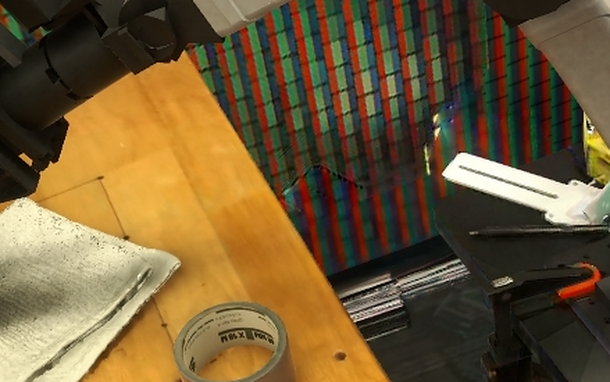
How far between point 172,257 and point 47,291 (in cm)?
11.5

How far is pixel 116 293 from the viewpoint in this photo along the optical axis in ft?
3.37

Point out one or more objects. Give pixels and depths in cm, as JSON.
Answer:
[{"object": "white cloth", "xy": [31, 350], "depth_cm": 98.9}, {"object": "white bracket", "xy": [574, 204], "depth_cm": 108.3}, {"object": "pen", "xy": [599, 231], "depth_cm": 104.7}]

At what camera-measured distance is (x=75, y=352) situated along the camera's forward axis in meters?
0.99

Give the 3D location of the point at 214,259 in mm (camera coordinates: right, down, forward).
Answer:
(-82, 62, 1055)

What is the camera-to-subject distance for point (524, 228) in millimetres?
1061

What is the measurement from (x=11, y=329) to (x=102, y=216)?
0.16m

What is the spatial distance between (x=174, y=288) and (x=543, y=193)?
361 mm

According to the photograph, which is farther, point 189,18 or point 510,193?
point 510,193

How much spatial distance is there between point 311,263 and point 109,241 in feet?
0.65

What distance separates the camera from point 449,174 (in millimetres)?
1143

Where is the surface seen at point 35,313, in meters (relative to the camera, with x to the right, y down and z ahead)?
(-0.236, 0.107, 1.026)

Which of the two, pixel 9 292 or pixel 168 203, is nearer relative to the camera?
pixel 9 292

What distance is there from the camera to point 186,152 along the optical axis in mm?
1181

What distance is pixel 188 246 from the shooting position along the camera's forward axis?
1.07 m

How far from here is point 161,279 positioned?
1030 mm

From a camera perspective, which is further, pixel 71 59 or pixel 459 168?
pixel 459 168

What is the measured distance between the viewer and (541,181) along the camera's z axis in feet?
3.66
